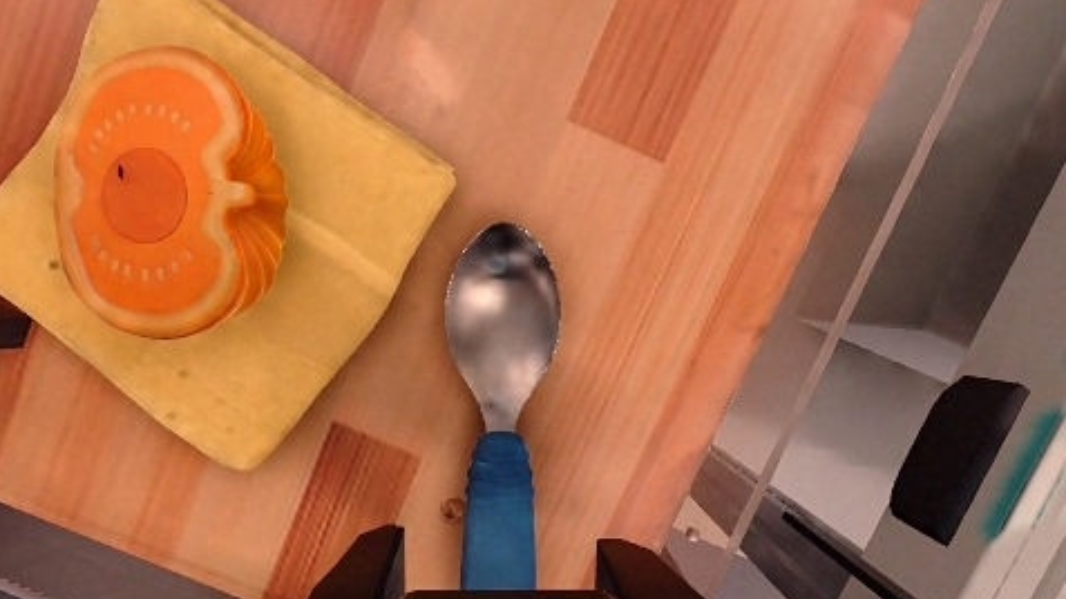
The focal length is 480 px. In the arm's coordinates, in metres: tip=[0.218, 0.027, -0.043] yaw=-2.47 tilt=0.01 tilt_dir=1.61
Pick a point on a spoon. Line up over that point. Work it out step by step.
Spoon: pixel (503, 282)
Going straight down, the gripper lands at: (499, 558)
Gap right in the image ≈ 0.001 m
Gap up in the image ≈ 0.073 m
Image right, in the arm's axes = (cos(yaw), sin(yaw)) = (cos(-2.47), sin(-2.47)) = (-0.783, -0.622)
Image up, in the arm's axes = (-sin(yaw), cos(yaw)) = (0.622, -0.783)
Move = gap right × image right + gap up × image up = 0.001 × (-0.783, -0.622) + 0.073 × (0.622, -0.783) = (0.045, -0.058) m
Goal = tip + move = (0.218, 0.027) + (0.045, -0.058) = (0.263, -0.031) m
Length of the move = √(0.045² + (-0.058)²) = 0.073 m
Lined up already (within 0.02 m)? 0.073 ≥ 0.02, so no
